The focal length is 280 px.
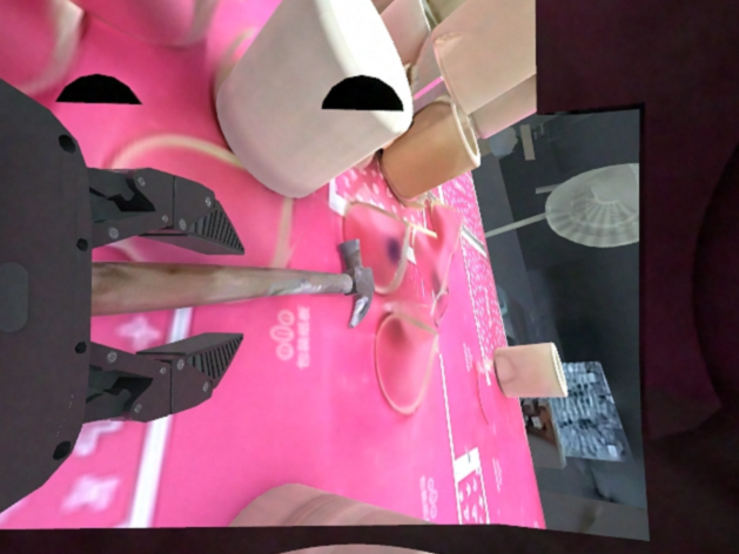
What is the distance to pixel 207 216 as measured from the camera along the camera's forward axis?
14.4 centimetres

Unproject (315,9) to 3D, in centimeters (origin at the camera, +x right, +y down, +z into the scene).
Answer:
(-3.6, -16.2, 17.8)

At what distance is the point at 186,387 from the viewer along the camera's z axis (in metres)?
0.123

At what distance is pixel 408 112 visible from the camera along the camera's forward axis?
251 millimetres

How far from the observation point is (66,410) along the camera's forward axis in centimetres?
5.6

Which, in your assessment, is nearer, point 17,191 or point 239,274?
point 17,191

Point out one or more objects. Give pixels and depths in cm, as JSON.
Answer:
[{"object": "cylinder", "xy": [529, 379], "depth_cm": 67.8}]

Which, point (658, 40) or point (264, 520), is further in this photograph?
point (264, 520)

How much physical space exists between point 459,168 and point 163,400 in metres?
0.481

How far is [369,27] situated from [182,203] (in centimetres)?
20.5

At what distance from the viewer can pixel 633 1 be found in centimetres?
1.5

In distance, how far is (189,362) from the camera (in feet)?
0.418

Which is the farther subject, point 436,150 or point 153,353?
point 436,150

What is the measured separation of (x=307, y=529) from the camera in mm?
13

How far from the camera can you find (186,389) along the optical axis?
4.82 inches

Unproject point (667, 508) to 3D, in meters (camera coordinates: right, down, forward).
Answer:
(0.012, 0.010, 0.012)

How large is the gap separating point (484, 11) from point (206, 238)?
43.7 centimetres

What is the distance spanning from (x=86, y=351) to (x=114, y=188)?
0.195 feet
